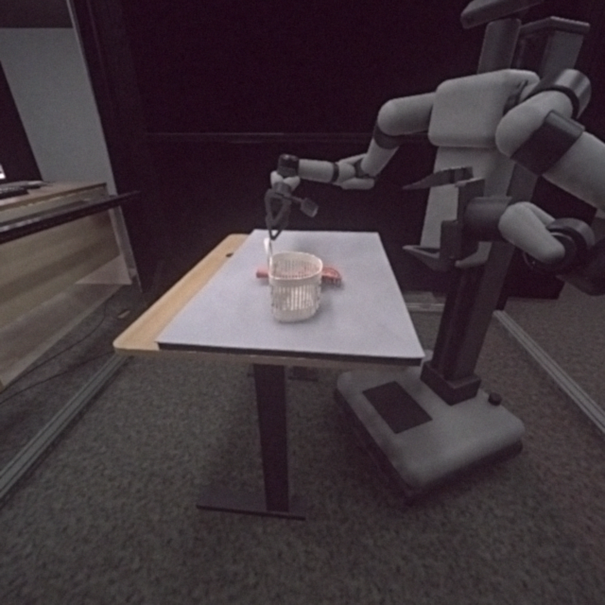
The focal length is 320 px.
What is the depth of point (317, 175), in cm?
101.5
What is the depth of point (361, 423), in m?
1.126
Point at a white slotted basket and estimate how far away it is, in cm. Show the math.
Pixel: (295, 312)
Edges: (269, 281), (321, 275)
Size in pixels = sqrt((321 - 269)^2 + (281 - 275)^2) = 52 px
Actual size: about 10.6 cm
Distance = focal length * actual size / size in pixels = 320 * 10.6 / 52 = 65.2 cm
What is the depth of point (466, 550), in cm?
88.1
